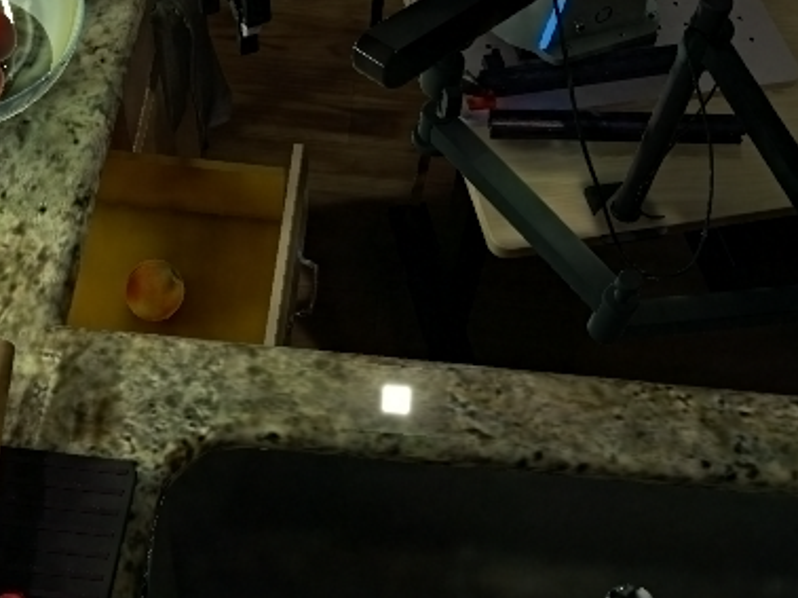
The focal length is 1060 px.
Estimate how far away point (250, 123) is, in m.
2.350
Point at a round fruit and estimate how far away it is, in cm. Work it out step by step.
Pixel: (161, 284)
Opposite edges: (154, 259), (154, 321)
Apparent size = 321 − 259 = 62 px
Physical size ≈ 6.8 cm
Depth = focal length × physical size ÷ apparent size = 1060 × 6.8 ÷ 62 = 116.3 cm
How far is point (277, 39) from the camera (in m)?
2.488
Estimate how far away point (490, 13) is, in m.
0.751
